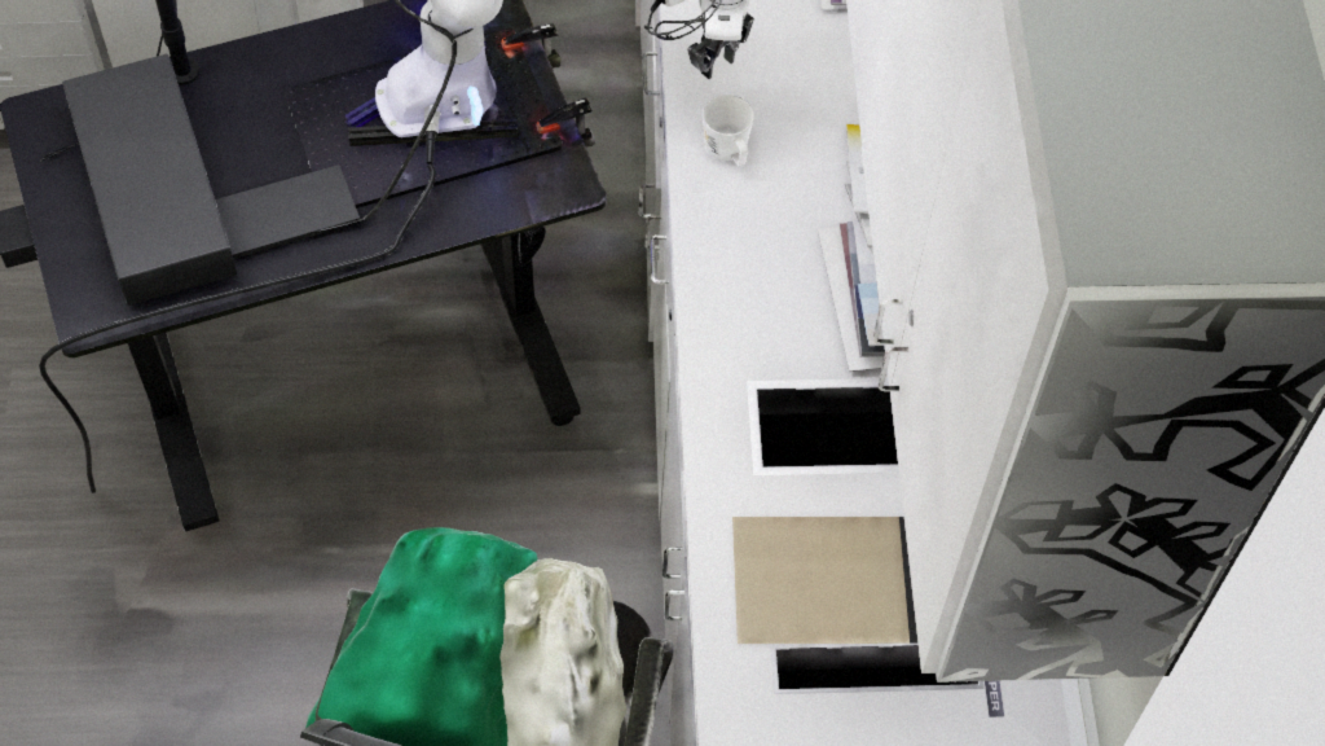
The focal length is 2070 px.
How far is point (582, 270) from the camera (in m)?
4.717
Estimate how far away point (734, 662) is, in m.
3.282
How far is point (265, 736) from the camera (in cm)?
410.1
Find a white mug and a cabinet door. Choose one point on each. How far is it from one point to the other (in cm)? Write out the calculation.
White mug: pixel (731, 141), depth ~ 375.0 cm
Cabinet door: pixel (973, 360), depth ~ 237.0 cm
Gap across the image ~ 46.6 cm
Depth gap = 375.0 - 237.0 = 138.0 cm
Total distance = sqrt(gap across the image**2 + depth gap**2) = sqrt(46.6**2 + 138.0**2) = 145.7 cm
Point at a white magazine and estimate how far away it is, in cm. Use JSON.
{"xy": [852, 350], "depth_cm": 358.5}
